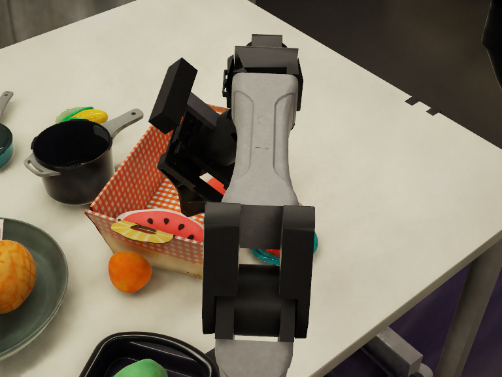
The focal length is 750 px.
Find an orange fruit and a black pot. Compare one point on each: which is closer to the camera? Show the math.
Orange fruit: pixel (130, 268), depth ≈ 97.6 cm
Black pot: pixel (87, 149), depth ≈ 118.2 cm
Comparison: 97.6 < 118.2
Answer: orange fruit
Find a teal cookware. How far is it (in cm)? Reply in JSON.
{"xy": [6, 154], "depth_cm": 117.4}
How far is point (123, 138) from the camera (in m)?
1.249
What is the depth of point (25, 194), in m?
1.141
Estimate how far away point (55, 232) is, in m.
1.083
